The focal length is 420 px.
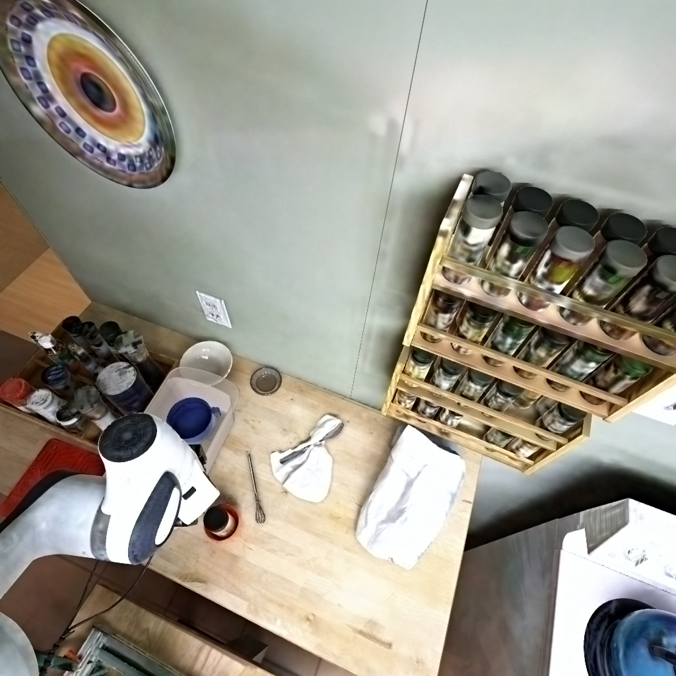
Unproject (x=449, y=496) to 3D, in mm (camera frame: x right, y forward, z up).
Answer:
(231, 858, -326)

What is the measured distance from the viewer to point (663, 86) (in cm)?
36.5

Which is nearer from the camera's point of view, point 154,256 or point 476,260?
point 476,260

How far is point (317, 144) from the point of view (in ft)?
1.777

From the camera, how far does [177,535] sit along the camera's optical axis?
3.032 ft

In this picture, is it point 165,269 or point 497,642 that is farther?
point 497,642

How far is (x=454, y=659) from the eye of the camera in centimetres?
134.6

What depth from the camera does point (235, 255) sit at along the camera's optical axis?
0.801 m

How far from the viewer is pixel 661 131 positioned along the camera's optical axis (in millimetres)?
393

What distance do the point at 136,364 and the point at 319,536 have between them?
590 millimetres

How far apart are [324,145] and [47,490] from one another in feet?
1.827

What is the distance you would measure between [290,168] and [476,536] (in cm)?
172.5

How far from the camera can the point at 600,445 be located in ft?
2.815

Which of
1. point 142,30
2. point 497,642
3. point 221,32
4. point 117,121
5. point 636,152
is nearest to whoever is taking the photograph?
point 636,152

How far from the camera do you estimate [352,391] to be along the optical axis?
1091 millimetres

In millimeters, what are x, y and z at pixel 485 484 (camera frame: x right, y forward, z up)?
(446, 1258, -442)

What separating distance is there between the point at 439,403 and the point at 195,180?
56.6 cm
